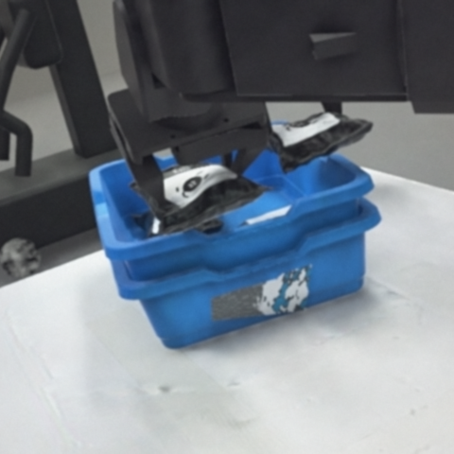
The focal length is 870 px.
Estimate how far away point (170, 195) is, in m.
0.685
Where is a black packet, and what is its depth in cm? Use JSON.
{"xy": [287, 141], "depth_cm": 75.6}
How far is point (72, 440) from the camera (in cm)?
65.5
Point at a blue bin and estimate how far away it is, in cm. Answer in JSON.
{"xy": [244, 293], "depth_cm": 74.2}
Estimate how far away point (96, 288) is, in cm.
94.2
